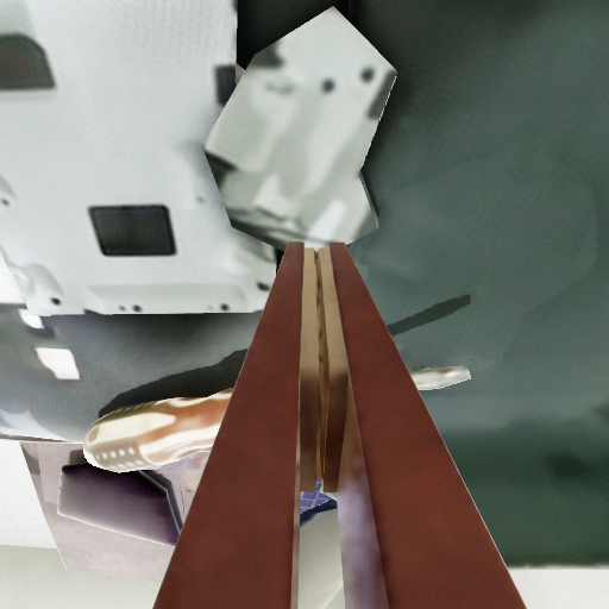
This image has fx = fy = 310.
Question: Left or right: where is the small silvery bracket at <274, 159> relative to the jaws?
Answer: Pretty sure it's left.

Question: How far should the end effector advance along its axis to be level with the screwdriver at <137, 422>?
Answer: 4.4 cm ahead.

Question: Is it the point at <454, 410> or the point at <406, 183> that's closer to the gripper fingers?
Answer: The point at <406, 183> is closer.

Question: Project the fingertip-to-point at <572, 252> vector onto the approach axis: how long is it?
Answer: 5.8 cm more.

Question: Sideways move to line up with the screwdriver at <137, 422>, please.
Answer: Best guess: 8.8 cm left.

